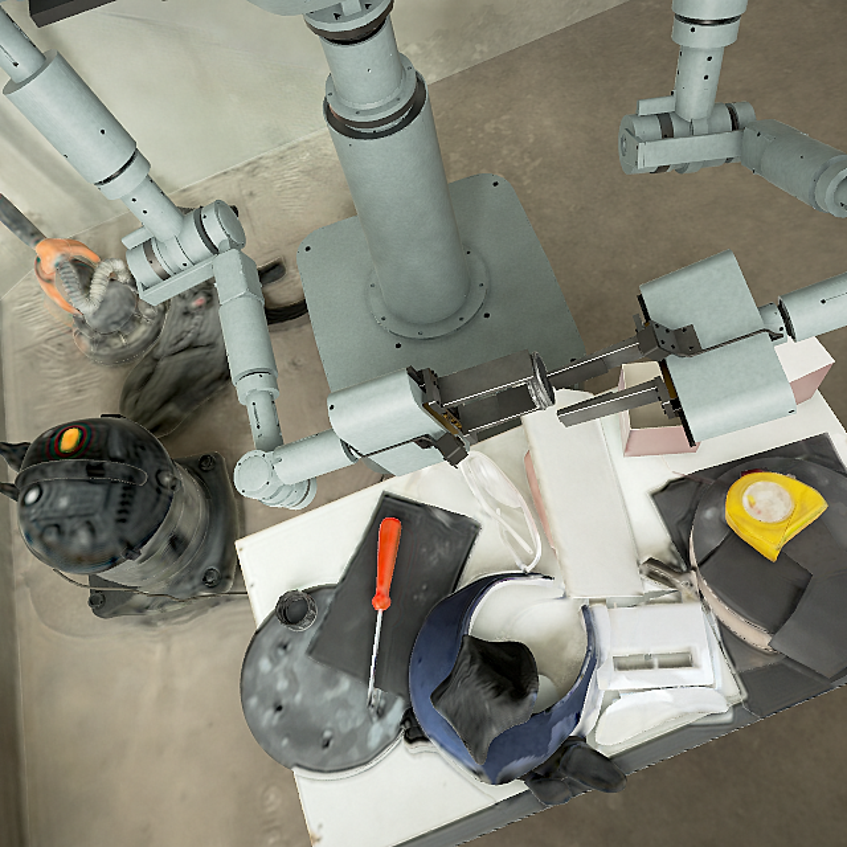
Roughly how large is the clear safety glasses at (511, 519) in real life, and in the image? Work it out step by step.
True span ≈ 16.0 cm
Edge pixels: (472, 451), (537, 563)
Span in the image = √((537 − 472)² + (563 − 451)²) = 129 px
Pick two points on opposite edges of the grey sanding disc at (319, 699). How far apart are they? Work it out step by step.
True span ≈ 21.0 cm
Edge pixels: (266, 615), (363, 767)
Span in the image = √((363 − 266)² + (767 − 615)²) = 180 px
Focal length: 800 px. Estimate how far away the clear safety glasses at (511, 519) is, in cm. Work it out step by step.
Depth = focal length × true span / span in the image = 800 × 16.0 / 129 = 99.2 cm
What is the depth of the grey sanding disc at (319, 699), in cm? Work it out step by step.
Depth = focal length × true span / span in the image = 800 × 21.0 / 180 = 93.3 cm
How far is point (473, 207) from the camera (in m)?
1.713
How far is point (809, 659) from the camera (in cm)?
83.1
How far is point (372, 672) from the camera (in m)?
0.900
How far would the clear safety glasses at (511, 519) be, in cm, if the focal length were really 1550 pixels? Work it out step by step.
Depth = focal length × true span / span in the image = 1550 × 16.0 / 129 = 192.2 cm
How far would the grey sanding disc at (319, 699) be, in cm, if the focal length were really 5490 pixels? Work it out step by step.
Depth = focal length × true span / span in the image = 5490 × 21.0 / 180 = 640.5 cm
